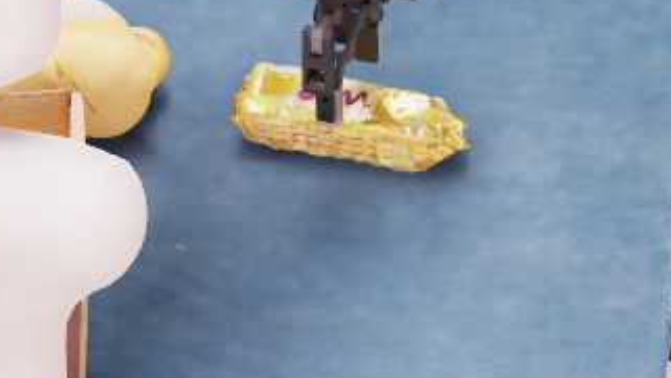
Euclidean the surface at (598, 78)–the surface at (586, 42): 5 cm.
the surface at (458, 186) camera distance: 449 cm.
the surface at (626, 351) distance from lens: 431 cm.
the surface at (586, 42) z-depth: 463 cm.
